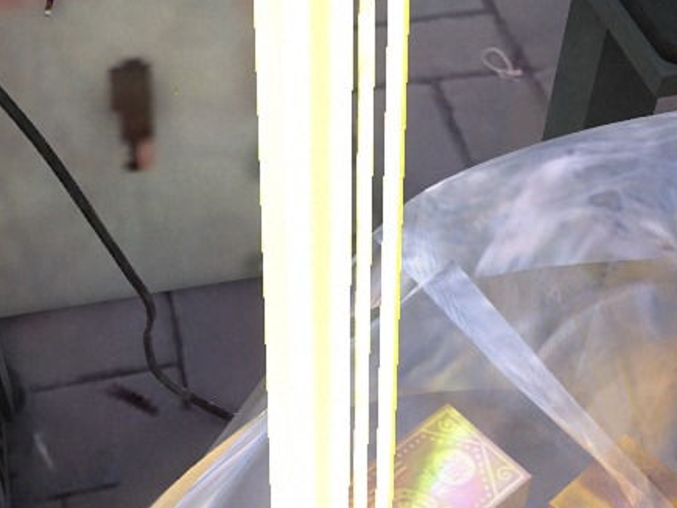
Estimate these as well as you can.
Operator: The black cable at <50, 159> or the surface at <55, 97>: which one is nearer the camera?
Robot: black cable at <50, 159>
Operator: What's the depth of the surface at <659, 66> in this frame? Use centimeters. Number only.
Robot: 52.0
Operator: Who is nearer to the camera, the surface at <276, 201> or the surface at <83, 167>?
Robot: surface at <276, 201>
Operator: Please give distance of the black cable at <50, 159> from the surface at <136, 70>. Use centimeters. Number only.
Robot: 17.9
